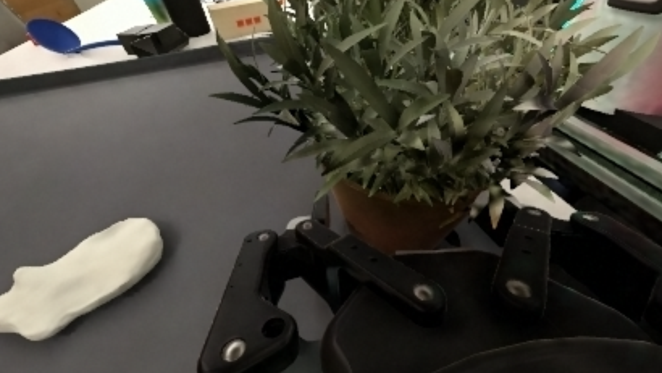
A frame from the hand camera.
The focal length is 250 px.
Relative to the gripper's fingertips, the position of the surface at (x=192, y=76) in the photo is higher.
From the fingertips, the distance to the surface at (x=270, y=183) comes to 10.3cm.
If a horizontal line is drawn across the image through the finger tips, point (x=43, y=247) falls below it.
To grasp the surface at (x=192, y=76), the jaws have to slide left.
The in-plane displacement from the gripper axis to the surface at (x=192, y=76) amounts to 25.9cm left and 7.2cm up.
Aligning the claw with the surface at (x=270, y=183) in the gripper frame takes 9.3cm left and 1.3cm down.
